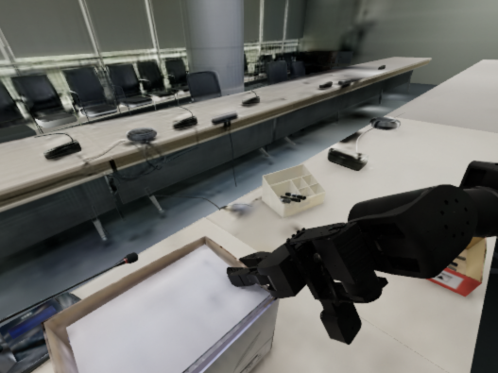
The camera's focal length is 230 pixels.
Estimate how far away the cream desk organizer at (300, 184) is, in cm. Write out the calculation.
Real size ≈ 25.5 cm
Edge pixels: (262, 201), (317, 180)
Size in pixels = √((317 - 262)² + (201 - 180)²) = 59 px
Depth = focal length · real size / size in pixels = 230 · 25.5 / 59 = 99.4 cm
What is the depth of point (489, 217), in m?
0.325
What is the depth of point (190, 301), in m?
0.424
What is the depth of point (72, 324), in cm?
41.1
